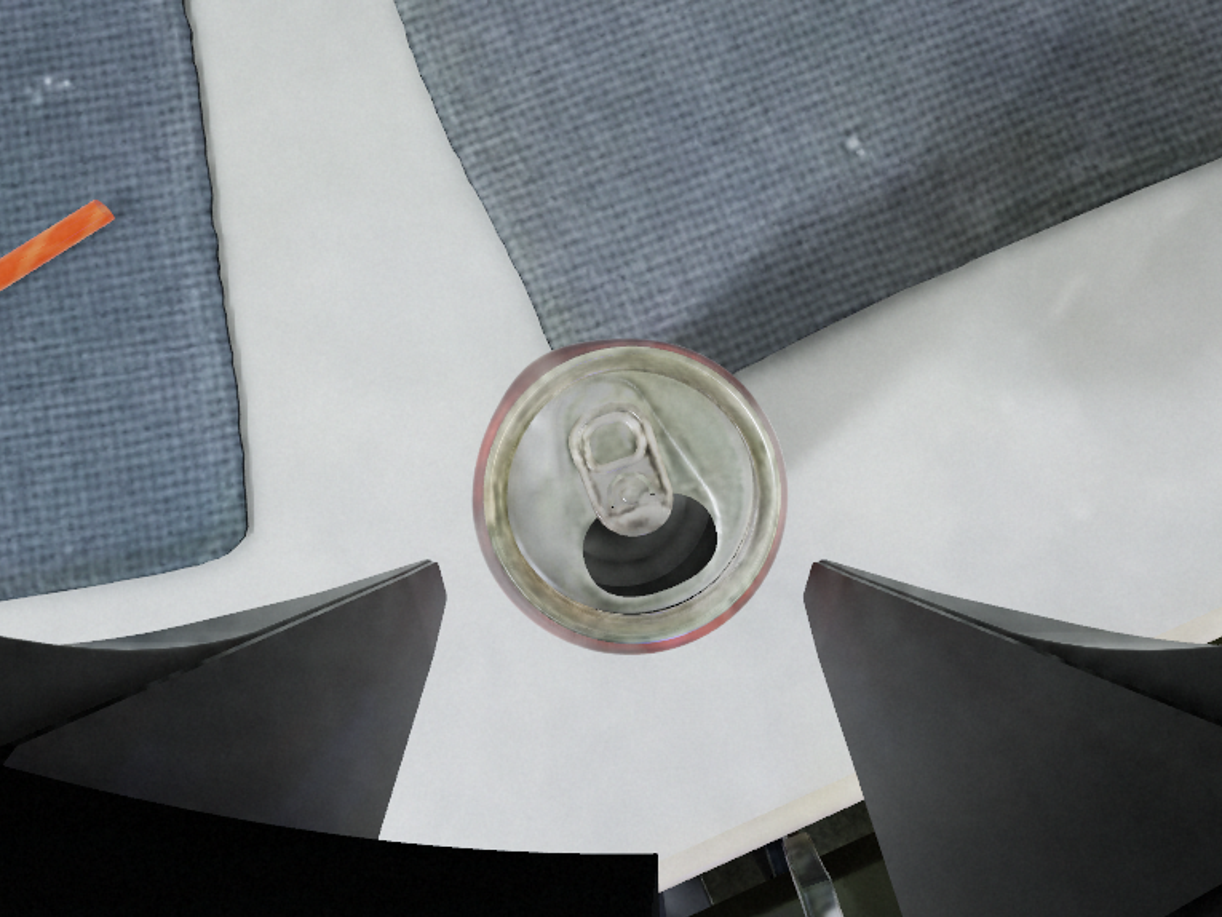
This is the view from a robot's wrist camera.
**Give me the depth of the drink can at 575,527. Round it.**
Roughly 0.13 m from the viewpoint.

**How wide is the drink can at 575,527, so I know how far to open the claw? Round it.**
roughly 0.06 m

